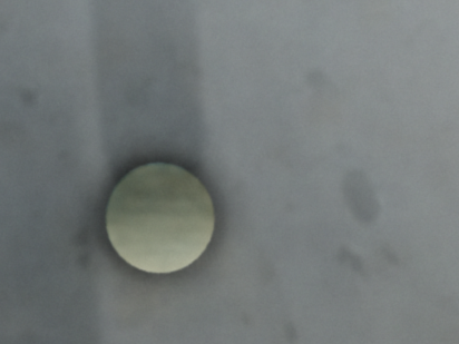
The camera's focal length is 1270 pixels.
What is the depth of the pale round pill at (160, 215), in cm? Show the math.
Actual size ~ 1.1 cm
Edges: (160, 162), (160, 272)
Size in pixels = 272 - 162 = 110 px
Distance from the camera = focal length * actual size / size in pixels = 1270 * 1.1 / 110 = 12.7 cm
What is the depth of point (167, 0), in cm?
13.3
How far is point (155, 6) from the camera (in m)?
0.13
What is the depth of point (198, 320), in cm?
13.1
